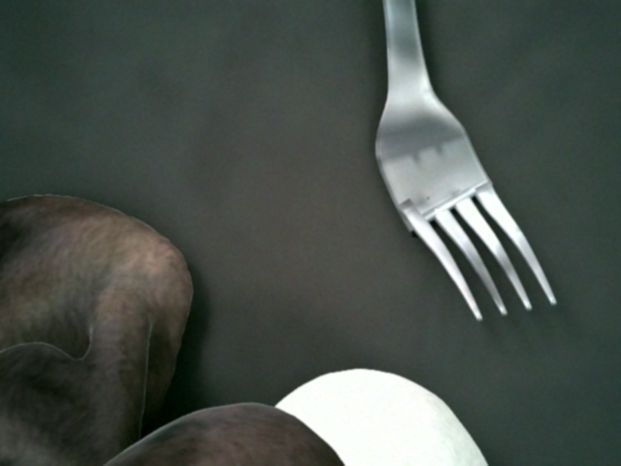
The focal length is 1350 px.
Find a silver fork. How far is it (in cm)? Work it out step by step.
Pixel: (439, 149)
Edge pixels: (388, 190), (474, 149)
Size in the image = √((474 − 388)² + (190 − 149)²) = 95 px
Physical size ≈ 2.3 cm
Distance = focal length × physical size ÷ size in the image = 1350 × 2.3 ÷ 95 = 32.7 cm
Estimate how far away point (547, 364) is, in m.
0.319
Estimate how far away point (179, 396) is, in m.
0.326
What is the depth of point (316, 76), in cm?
33.4
